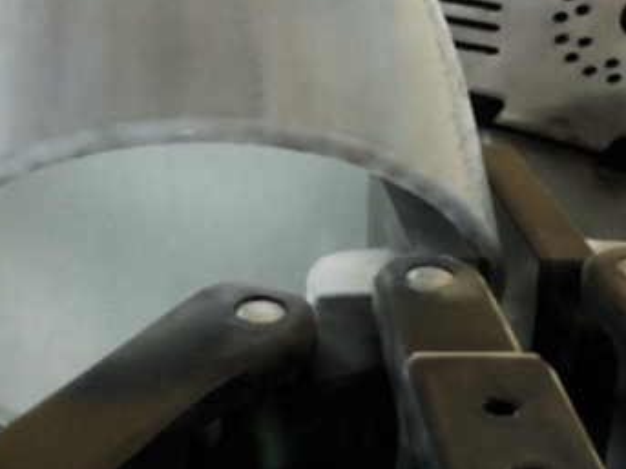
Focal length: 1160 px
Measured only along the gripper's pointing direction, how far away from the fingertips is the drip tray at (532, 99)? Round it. 0.18 meters.
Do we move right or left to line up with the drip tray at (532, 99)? Right.
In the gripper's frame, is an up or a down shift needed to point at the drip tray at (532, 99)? Down.
